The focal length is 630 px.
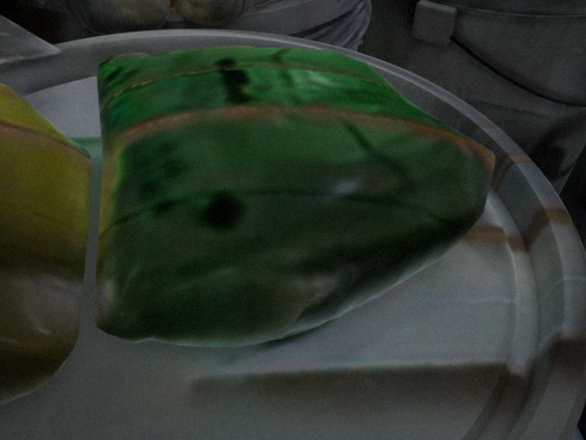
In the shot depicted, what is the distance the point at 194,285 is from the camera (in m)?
0.169

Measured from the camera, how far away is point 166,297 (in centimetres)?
16.8

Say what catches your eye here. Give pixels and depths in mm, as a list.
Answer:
- green bag [246, 143]: 193 mm

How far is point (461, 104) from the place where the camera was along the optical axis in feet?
0.979

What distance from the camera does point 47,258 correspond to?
0.568 ft

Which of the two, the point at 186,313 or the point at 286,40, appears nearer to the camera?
the point at 186,313

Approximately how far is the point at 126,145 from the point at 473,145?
4.60 inches

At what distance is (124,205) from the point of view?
18.8 cm

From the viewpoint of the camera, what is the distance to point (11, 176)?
188mm

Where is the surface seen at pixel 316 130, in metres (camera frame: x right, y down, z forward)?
(0.007, -0.028, 0.199)

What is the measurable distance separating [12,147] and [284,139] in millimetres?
85

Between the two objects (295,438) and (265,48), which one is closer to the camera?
(295,438)

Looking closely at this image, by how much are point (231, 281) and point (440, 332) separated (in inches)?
3.16

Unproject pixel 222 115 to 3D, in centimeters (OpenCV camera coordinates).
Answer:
(-2.3, -3.3, 20.2)

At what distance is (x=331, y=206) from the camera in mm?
182

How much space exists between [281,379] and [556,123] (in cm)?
47.0

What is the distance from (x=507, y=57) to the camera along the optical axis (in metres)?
0.517

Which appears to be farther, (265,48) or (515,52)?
(515,52)
